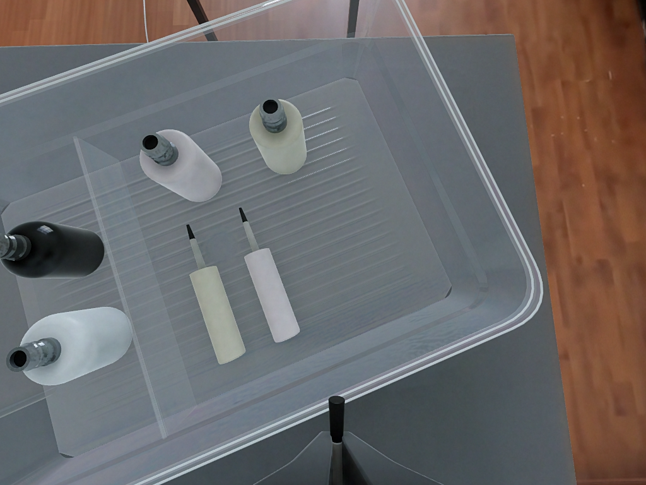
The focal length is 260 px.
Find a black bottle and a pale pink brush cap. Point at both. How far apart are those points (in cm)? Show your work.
Black bottle: pixel (64, 246), depth ~ 14.0 cm
Pale pink brush cap: pixel (277, 303), depth ~ 14.8 cm
Gap in the image plane ~ 12.0 cm
Depth gap = 14.8 - 14.0 = 0.8 cm
Distance = sqrt(gap in the image plane**2 + depth gap**2) = sqrt(12.0**2 + 0.8**2) = 12.0 cm
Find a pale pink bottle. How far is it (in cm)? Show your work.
Position in the image: (167, 156)
Edge pixels: (139, 140), (220, 185)
Apparent size = sqrt((220 - 139)**2 + (185 - 140)**2) = 93 px
Real size ~ 5.1 cm
Distance from the camera = focal length * real size / apparent size = 260 * 5.1 / 93 = 14.3 cm
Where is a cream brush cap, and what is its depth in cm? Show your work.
Position in the image: (212, 313)
Edge pixels: (188, 224), (233, 359)
Apparent size = sqrt((233 - 188)**2 + (359 - 224)**2) = 142 px
Real size ~ 8.6 cm
Distance from the camera = focal length * real size / apparent size = 260 * 8.6 / 142 = 15.7 cm
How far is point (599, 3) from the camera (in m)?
1.03
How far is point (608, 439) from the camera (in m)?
0.83
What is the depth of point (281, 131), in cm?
13.6
